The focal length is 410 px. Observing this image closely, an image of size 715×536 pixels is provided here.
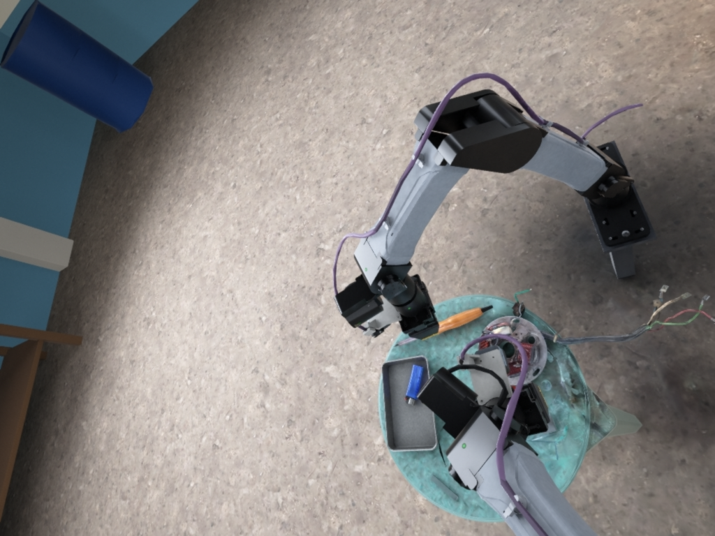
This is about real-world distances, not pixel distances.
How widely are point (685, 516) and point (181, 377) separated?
2.023 m

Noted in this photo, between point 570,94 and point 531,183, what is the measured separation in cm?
33.1

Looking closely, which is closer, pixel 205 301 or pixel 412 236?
pixel 412 236

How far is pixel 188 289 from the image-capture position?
2.307m

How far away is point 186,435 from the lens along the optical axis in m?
1.938

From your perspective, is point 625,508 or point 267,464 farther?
point 267,464

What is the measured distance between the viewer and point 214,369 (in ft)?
6.458

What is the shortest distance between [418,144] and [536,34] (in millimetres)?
1369

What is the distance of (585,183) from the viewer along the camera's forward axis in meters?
0.623

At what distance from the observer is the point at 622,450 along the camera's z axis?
1006 mm

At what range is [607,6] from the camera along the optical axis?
54.52 inches

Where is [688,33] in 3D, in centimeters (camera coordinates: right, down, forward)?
(98.7, -70.0, 121.2)

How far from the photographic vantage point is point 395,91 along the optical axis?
184.2cm

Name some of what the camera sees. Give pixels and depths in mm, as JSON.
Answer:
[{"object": "orange handled soldering iron", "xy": [466, 315], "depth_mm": 829}, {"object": "blue lighter", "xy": [419, 373], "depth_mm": 858}, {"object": "sleeved wiring harness", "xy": [645, 328], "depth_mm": 674}, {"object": "tin tray", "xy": [406, 419], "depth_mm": 856}]

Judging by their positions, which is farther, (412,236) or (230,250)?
(230,250)

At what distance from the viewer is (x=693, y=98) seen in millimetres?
1152

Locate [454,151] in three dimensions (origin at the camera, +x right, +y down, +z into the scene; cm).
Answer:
(10.7, -12.9, 44.8)

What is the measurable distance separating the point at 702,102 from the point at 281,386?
1693mm
